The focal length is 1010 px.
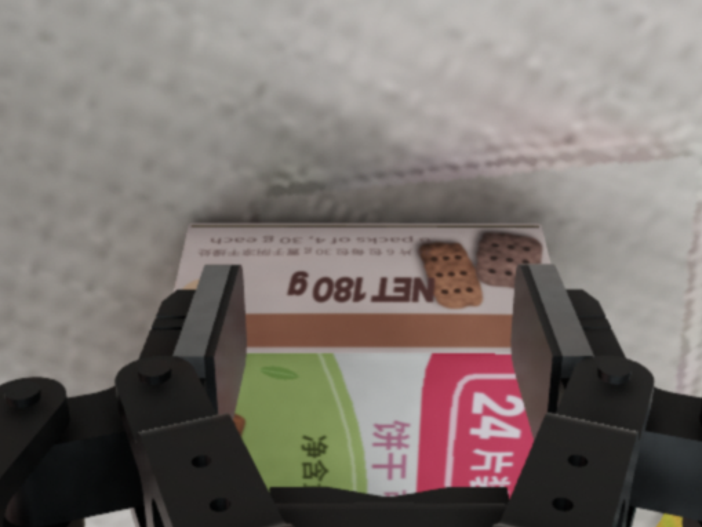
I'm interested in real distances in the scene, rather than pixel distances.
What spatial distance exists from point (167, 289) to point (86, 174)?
0.042 metres

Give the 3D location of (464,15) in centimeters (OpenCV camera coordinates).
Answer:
(2.7, -5.8, 23.7)

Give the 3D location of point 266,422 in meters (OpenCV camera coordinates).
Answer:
(-0.020, 0.039, 0.247)

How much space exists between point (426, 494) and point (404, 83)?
139mm

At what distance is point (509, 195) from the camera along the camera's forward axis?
268 millimetres

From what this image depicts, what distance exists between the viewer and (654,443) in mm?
149

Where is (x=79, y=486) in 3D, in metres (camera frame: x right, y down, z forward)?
(-0.040, 0.033, 0.151)

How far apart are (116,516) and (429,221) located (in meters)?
0.162

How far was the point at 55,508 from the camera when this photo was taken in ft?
0.495

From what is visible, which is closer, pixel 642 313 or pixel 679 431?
pixel 679 431

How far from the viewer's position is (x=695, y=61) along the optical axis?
0.244 metres

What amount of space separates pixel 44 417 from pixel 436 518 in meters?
0.058

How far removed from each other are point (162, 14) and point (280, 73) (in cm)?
3.1

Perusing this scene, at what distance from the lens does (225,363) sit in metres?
0.173

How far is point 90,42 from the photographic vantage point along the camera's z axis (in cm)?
24.2

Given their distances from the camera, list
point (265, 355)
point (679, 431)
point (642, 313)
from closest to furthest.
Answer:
1. point (679, 431)
2. point (265, 355)
3. point (642, 313)

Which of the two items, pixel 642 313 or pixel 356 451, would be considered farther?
pixel 642 313

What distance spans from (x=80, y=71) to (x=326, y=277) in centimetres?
7.8

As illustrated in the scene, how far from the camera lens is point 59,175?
0.265m

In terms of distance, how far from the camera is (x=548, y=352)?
164 millimetres

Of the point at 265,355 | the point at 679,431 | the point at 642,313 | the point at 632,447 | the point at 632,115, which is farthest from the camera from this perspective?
the point at 642,313

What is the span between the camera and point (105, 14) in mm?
238

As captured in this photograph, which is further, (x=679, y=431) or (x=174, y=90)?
(x=174, y=90)
